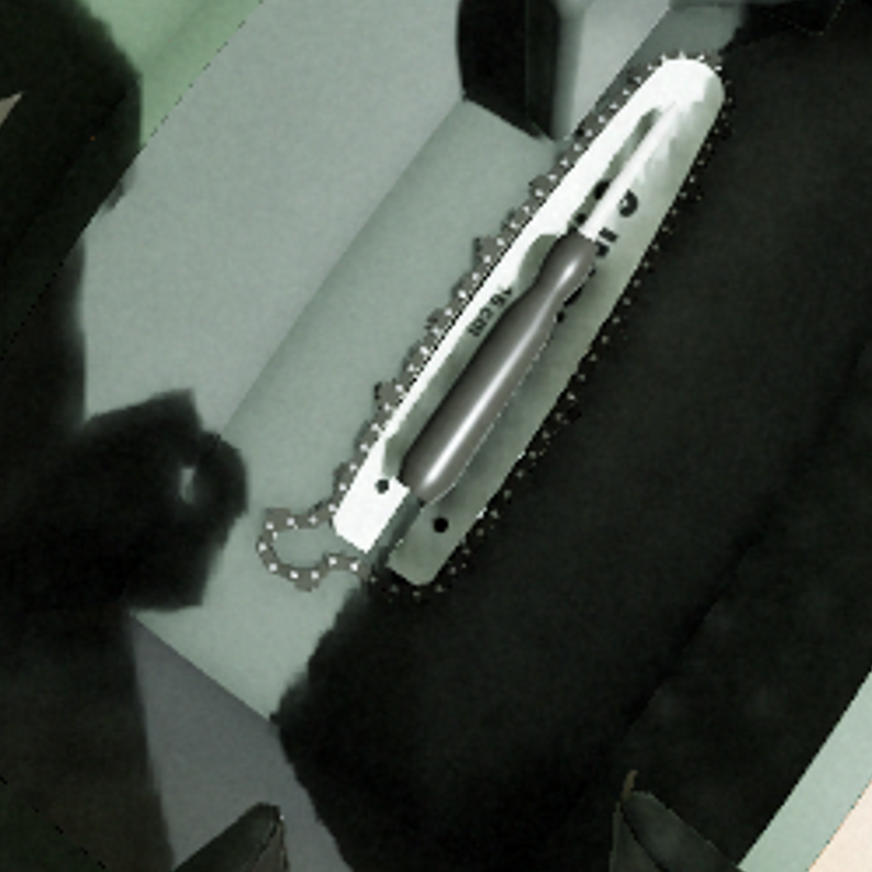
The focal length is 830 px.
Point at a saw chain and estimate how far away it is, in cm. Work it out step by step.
Location: (607, 113)
Endpoints: (460, 287), (585, 384)
Apparent size = √((585 - 460)² + (384 - 287)²) = 158 px
True size ≈ 4.6 cm
Distance = focal length · true size / apparent size = 830 · 4.6 / 158 = 24.2 cm
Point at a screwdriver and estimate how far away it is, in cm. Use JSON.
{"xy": [446, 443], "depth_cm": 21.8}
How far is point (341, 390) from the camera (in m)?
0.241
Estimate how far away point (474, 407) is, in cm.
21.9
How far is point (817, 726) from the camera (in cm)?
12.2
